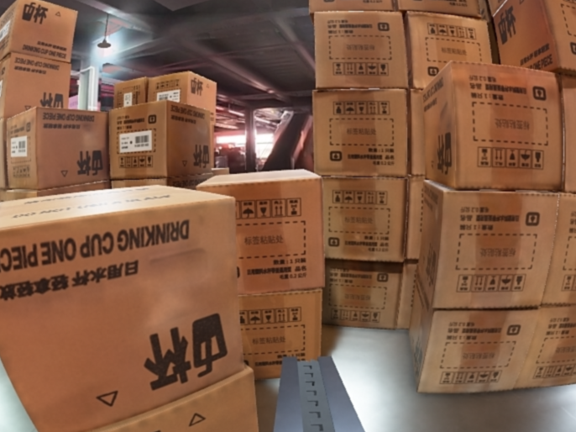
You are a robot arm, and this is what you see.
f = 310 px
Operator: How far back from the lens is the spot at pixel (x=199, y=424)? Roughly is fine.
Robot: Approximately 7 inches.
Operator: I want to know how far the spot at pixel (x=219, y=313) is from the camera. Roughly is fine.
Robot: About 7 inches.
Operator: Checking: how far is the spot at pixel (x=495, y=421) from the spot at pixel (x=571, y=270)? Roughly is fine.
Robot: It comes to 7 inches.
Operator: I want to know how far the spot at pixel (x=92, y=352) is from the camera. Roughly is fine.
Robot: Close to 5 inches.
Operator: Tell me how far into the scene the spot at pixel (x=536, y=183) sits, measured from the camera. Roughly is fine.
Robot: Maybe 9 inches.
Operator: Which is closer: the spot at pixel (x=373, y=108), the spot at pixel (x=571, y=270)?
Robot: The spot at pixel (x=571, y=270) sits closer.
